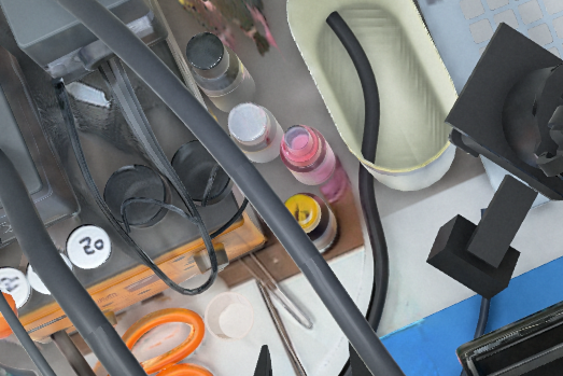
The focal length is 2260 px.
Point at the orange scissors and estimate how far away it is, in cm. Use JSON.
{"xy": [159, 362], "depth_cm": 162.3}
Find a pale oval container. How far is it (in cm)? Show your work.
Position in the image: (397, 23)
Edge pixels: (320, 96), (432, 41)
Apparent size = √((432 − 320)² + (96 − 41)²) = 125 px
Actual size ≈ 8.3 cm
Depth = focal length × actual size / apparent size = 2260 × 8.3 / 125 = 150.1 cm
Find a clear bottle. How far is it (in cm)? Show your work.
Position in the image: (203, 51)
Edge pixels: (199, 87), (237, 56)
Apparent size = √((237 − 199)² + (87 − 56)²) = 49 px
Actual size ≈ 3.4 cm
Depth = focal length × actual size / apparent size = 2260 × 3.4 / 49 = 156.8 cm
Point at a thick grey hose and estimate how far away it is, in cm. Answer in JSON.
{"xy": [135, 57], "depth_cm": 123.6}
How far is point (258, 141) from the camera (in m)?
1.584
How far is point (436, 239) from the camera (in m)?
1.257
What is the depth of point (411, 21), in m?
1.564
